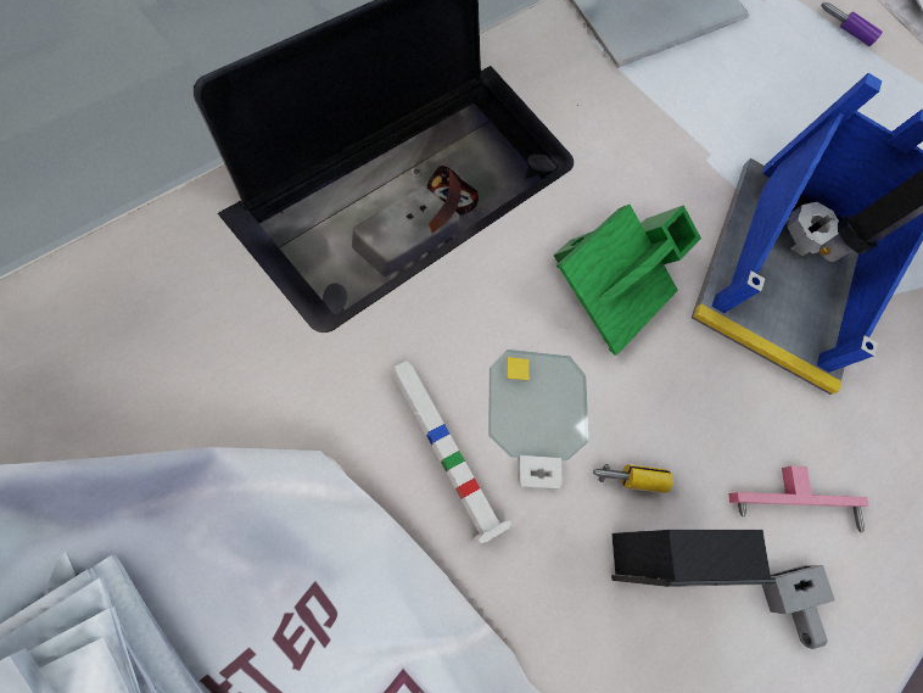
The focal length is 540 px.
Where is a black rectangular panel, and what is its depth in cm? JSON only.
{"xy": [357, 79], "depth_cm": 38.7}
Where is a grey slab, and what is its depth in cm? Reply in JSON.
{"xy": [654, 10], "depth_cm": 52.2}
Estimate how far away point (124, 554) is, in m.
0.27
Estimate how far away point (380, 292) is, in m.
0.39
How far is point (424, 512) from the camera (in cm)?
35.3
